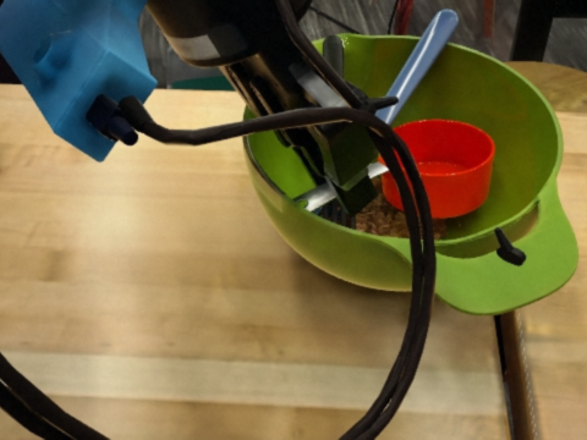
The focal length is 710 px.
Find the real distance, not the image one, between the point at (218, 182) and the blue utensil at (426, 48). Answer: 175 millimeters.
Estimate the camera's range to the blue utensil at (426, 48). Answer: 469 millimeters.
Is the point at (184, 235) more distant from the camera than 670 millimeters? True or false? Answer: False.
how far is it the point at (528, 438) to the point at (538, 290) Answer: 90 millimeters.
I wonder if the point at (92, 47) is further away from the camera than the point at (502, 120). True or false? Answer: False.
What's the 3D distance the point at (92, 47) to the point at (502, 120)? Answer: 303 millimeters.
